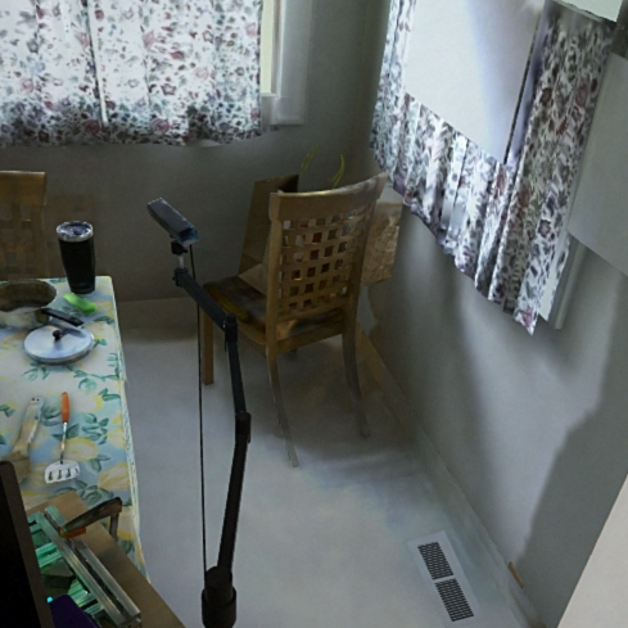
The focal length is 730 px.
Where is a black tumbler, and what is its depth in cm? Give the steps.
Position in the image: (73, 253)
Edges: (73, 222), (83, 295)
Apparent size = sqrt((83 - 73)**2 + (295 - 222)**2) = 74 px
Physical size ~ 18.6 cm
Depth = focal length * physical size / apparent size = 730 * 18.6 / 74 = 183.5 cm
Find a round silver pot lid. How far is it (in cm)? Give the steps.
Position in the image: (68, 343)
Edges: (23, 344), (94, 344)
Apparent size = 94 - 23 = 71 px
Physical size ~ 15.8 cm
Depth = focal length * physical size / apparent size = 730 * 15.8 / 71 = 162.5 cm
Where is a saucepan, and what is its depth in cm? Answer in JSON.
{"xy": [23, 310], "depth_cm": 184.0}
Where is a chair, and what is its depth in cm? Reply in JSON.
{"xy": [258, 317], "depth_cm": 250.3}
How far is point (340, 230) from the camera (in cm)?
231.7
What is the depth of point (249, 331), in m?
2.471
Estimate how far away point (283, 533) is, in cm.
233.8
